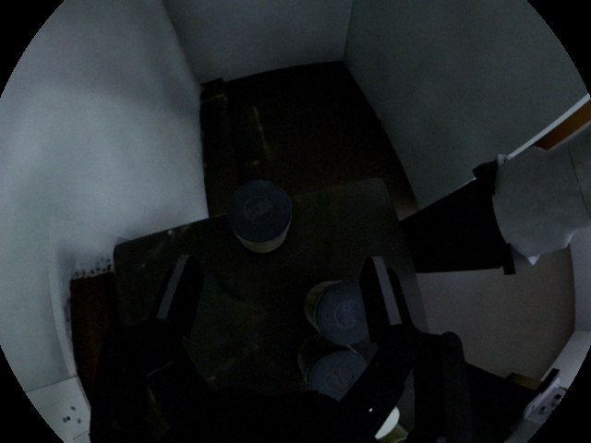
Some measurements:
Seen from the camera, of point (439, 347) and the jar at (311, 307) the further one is the jar at (311, 307).
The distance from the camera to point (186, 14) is 31.9 in.
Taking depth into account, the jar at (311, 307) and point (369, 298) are 8.7 in apart.
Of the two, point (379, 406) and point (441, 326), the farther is point (441, 326).
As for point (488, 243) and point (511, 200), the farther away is point (488, 243).
